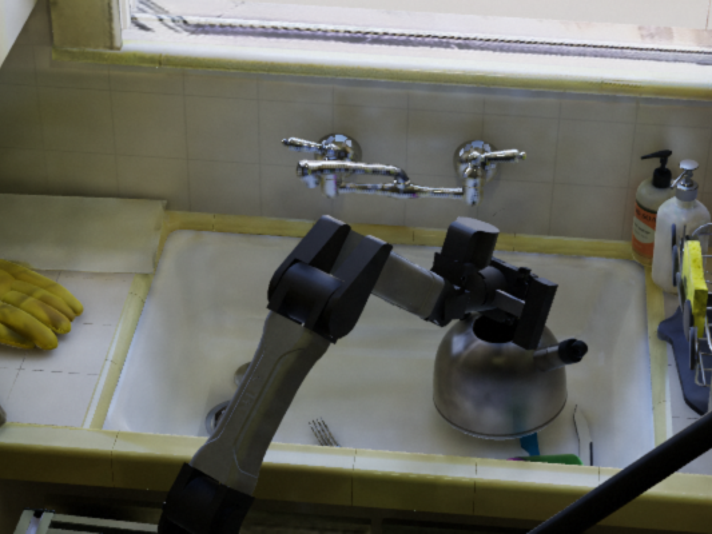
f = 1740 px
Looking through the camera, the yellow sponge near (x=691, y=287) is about 224 cm away.
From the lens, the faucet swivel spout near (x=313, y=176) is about 239 cm away.
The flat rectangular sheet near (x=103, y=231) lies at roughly 259 cm from the camera.
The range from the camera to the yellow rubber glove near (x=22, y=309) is 241 cm.
